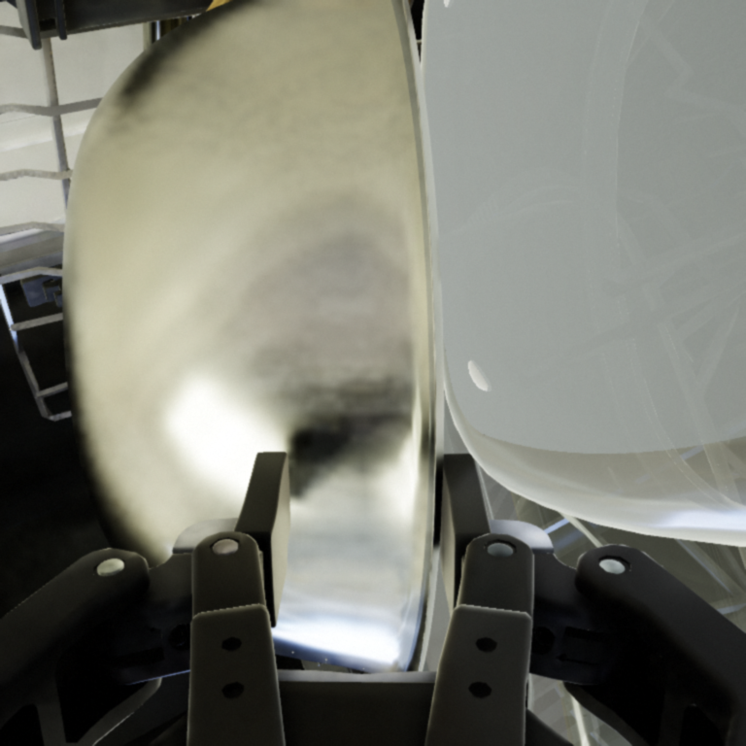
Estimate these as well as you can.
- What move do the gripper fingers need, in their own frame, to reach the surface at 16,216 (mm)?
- Left 215mm, then up 12mm, then forward 310mm
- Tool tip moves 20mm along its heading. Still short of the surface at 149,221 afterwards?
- Yes
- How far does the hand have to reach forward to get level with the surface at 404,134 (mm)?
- 29mm
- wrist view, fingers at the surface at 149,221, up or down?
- Up
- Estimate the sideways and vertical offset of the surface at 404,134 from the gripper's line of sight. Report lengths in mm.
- Right 9mm, then up 79mm
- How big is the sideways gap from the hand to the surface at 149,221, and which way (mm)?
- Left 55mm
